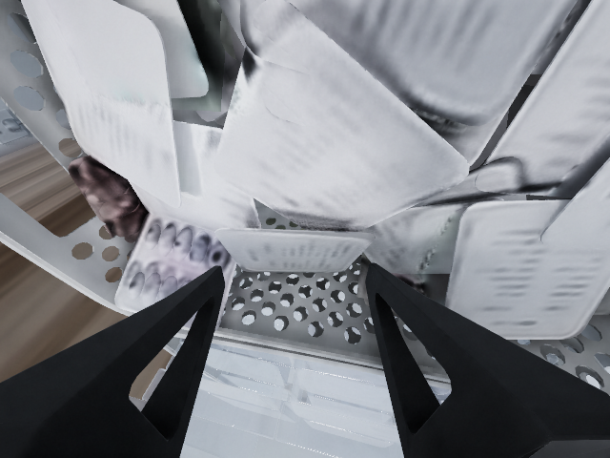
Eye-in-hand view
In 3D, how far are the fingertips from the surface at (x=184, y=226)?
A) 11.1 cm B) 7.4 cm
B)

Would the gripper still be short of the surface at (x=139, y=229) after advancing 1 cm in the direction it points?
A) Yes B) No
A)

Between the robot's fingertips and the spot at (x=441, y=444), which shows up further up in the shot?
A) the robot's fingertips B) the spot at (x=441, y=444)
A)

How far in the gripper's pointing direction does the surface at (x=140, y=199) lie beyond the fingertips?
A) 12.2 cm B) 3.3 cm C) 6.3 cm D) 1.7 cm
B)

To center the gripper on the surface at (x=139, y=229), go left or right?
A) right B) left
B)

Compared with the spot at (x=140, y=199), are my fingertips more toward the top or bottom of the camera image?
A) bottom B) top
A)

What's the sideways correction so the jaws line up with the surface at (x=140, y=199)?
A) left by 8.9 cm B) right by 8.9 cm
A)

